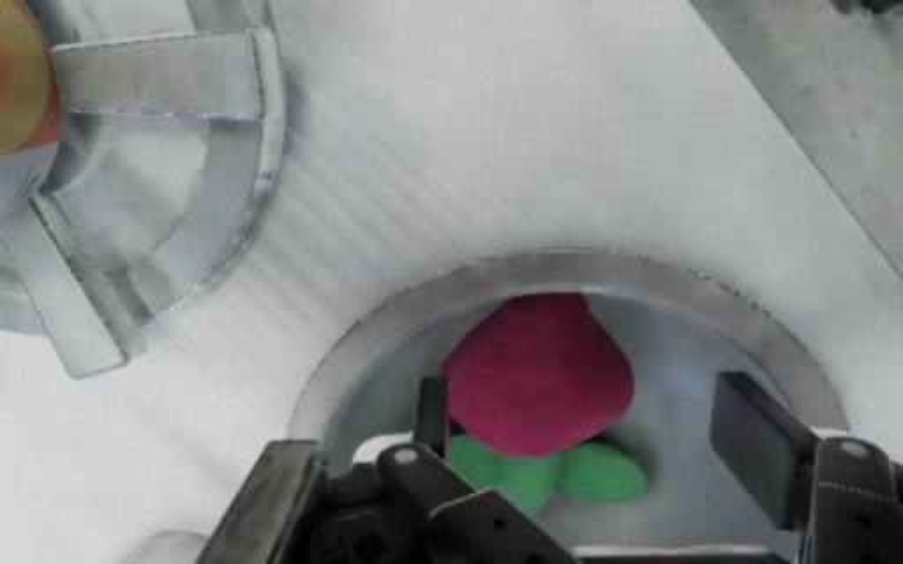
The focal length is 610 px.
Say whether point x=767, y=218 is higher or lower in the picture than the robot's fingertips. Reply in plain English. Point x=767, y=218 is higher in the picture.
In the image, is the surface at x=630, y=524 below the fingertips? Yes.
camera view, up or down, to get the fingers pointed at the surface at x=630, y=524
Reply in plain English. Aiming the end effector at the surface at x=630, y=524 requires, in the camera image, a move down.
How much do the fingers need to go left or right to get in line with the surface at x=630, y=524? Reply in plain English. The horizontal offset in the image from the tool tip to the surface at x=630, y=524 is 34 millimeters right.
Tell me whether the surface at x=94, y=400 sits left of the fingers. Yes.
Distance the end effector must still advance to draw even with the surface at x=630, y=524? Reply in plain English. The forward offset of the surface at x=630, y=524 from the gripper's fingertips along the approach axis is 47 millimeters.
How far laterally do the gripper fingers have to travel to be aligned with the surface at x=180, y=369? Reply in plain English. Measured sideways from the fingers, the position of the surface at x=180, y=369 is 112 millimeters left.
